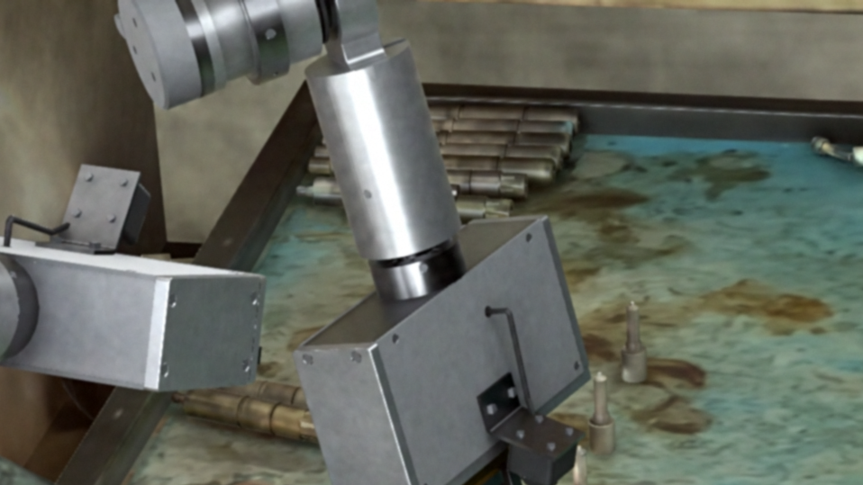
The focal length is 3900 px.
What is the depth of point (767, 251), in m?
2.220
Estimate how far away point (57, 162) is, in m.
2.719
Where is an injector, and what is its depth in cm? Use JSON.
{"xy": [218, 403], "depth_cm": 207.4}
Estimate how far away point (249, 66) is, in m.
1.681
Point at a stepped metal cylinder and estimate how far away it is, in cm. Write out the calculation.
Pixel: (599, 443)
Edges: (599, 372), (602, 455)
Size in the image = sqrt((602 - 599)**2 + (455 - 372)**2) = 83 px
Actual size ~ 4.5 cm
Distance = focal length * actual size / size in the image = 3900 * 4.5 / 83 = 211.4 cm
